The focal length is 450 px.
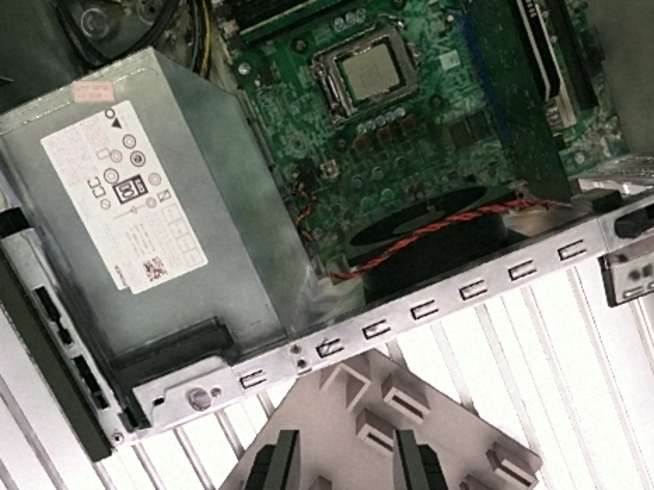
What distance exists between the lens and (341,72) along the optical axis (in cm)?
31.9

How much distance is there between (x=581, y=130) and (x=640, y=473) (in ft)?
1.044

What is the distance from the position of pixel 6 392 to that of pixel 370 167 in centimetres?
37.3

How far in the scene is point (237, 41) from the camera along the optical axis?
304 millimetres

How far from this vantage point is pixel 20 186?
0.675ft

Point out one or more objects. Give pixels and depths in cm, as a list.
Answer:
- green memory module (293, 13): 29.5 cm
- processor (369, 74): 31.4 cm

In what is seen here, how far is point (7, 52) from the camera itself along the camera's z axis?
0.255m

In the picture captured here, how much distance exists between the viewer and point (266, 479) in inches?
5.47

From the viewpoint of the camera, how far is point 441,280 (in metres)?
0.193

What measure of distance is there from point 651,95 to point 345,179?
0.692ft

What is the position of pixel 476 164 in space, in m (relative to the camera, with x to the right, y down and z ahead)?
(0.112, -0.060, 0.329)

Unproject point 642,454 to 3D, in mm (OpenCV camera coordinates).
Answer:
(281, 186, 391)

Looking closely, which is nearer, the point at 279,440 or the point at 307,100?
the point at 279,440

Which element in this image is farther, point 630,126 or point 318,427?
point 318,427

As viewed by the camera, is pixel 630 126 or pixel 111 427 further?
pixel 630 126

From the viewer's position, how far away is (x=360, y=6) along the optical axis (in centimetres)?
31.3

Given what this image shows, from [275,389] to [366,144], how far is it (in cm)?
22.1

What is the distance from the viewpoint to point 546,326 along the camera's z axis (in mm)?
372
